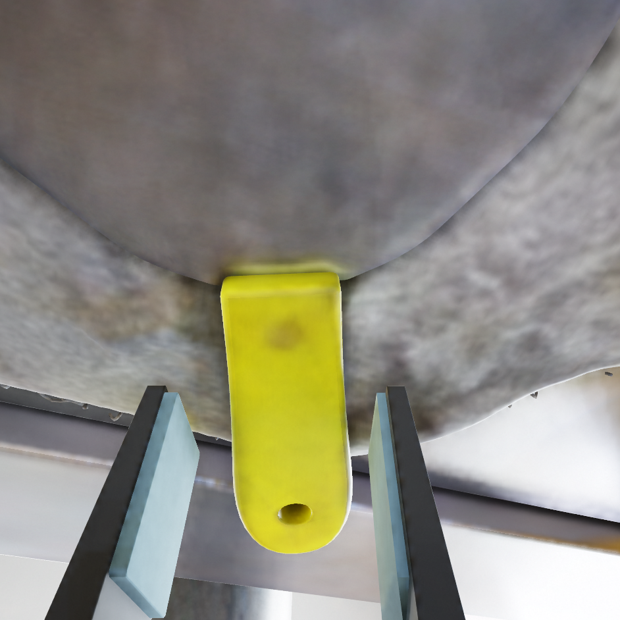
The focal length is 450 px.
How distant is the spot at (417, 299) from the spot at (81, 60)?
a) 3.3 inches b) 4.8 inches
a

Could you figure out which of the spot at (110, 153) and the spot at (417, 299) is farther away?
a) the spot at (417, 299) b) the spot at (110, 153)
a

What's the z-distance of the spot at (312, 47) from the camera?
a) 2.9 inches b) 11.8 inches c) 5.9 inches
a

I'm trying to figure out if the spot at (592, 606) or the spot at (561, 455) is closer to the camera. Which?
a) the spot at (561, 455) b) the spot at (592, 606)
a

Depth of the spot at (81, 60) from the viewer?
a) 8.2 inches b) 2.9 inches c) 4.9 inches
b

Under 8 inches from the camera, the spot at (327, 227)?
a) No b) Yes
b

